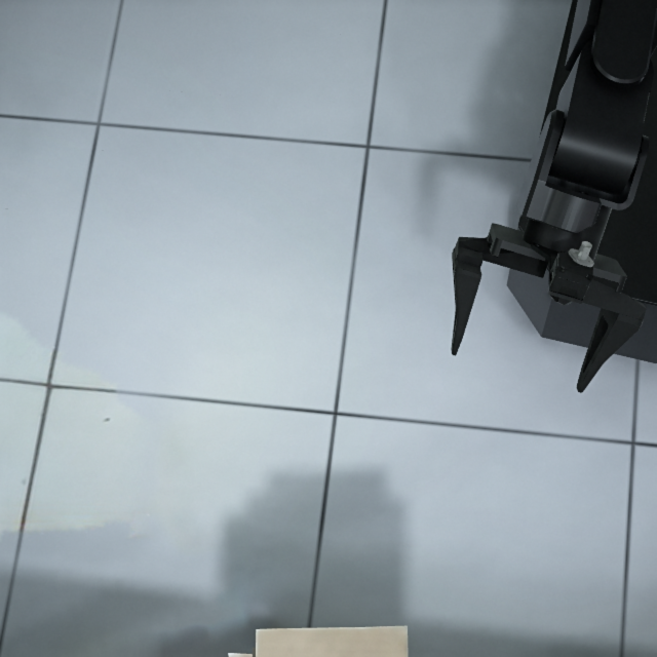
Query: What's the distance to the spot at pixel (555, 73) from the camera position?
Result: around 1914 millimeters
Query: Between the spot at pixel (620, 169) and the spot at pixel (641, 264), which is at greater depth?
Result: the spot at pixel (641, 264)
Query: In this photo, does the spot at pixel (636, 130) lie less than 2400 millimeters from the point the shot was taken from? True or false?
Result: true
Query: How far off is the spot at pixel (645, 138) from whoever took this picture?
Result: around 1111 millimeters
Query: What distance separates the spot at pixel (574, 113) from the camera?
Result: around 1096 millimeters
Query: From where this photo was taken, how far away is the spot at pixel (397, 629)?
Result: around 1181 millimeters
